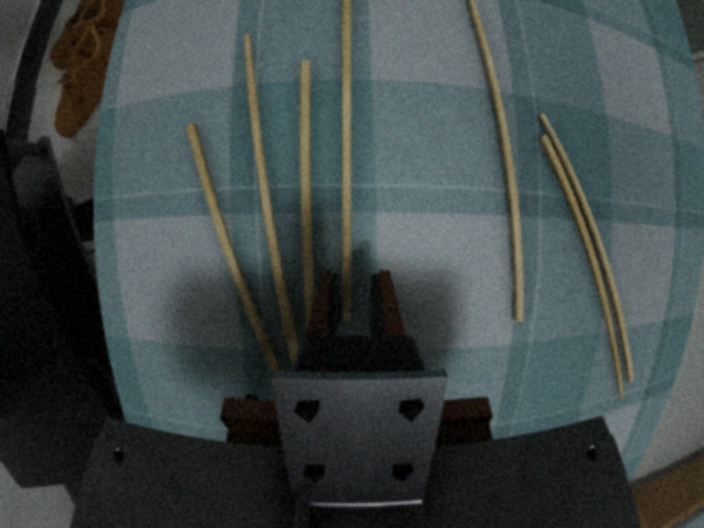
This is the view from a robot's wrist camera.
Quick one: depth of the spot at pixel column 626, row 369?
7.0 inches
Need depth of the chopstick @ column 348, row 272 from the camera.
6.4 inches
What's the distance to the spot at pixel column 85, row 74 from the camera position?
17.7 inches
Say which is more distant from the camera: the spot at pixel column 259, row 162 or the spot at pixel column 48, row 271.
The spot at pixel column 48, row 271
